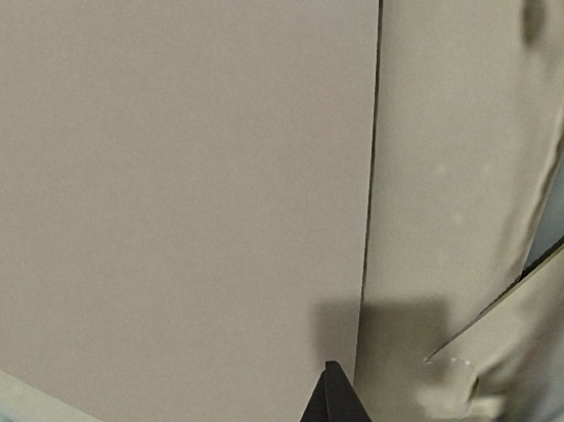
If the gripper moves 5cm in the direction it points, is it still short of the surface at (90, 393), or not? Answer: Yes.
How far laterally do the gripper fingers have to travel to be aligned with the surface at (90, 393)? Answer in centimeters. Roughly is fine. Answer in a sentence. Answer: Lining my fingers up with the surface at (90, 393) takes a sideways move of 13cm left.
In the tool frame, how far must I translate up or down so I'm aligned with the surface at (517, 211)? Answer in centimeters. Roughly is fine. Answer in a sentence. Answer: The TCP, moving up or down in gripper coordinates to center on the surface at (517, 211), needs to go 4cm up.
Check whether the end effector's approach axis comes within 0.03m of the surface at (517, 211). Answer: No.
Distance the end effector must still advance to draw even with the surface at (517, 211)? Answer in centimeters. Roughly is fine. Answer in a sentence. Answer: Projected onto the approach axis, the distance from the fingertips to the surface at (517, 211) comes to 2cm.
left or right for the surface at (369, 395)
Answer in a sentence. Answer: The surface at (369, 395) lies to the gripper's right.
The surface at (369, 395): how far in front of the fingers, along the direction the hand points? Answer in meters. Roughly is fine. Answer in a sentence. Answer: In the pointing direction, the distance still to close between the jaws and the surface at (369, 395) is 0.03m.
